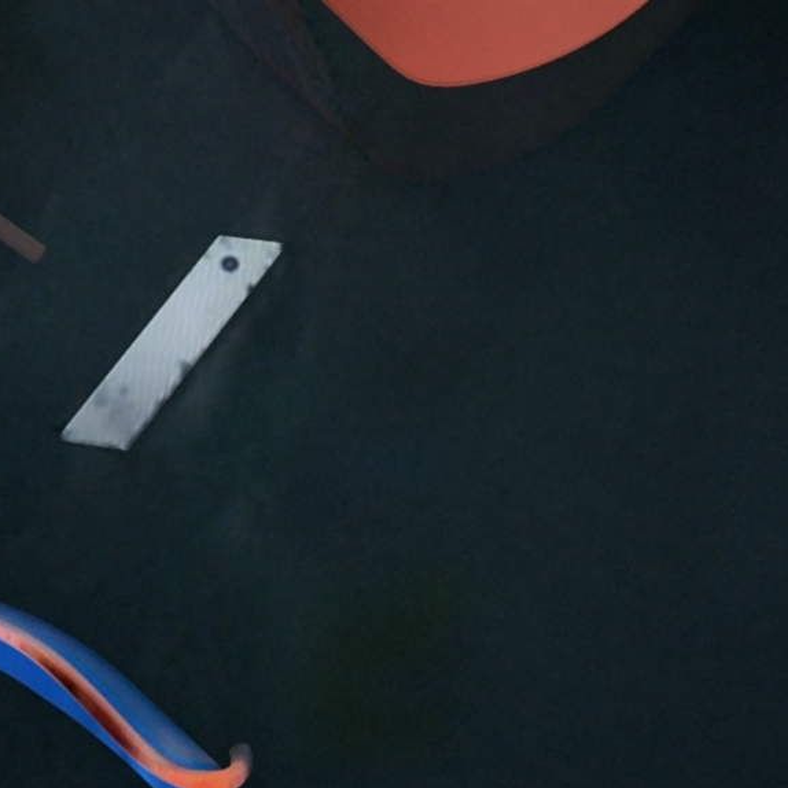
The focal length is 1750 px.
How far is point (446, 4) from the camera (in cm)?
48.7
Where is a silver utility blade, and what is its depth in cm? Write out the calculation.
Position in the image: (205, 302)
Edges: (92, 444), (255, 240)
Span in pixels = √((255 - 92)² + (444 - 240)²) = 261 px
Real span ≈ 7.9 cm
Distance = focal length · real span / span in pixels = 1750 · 7.9 / 261 = 53.0 cm
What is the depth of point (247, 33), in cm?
53.8
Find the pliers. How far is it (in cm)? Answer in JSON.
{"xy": [85, 699], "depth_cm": 45.0}
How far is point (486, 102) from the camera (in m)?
0.493
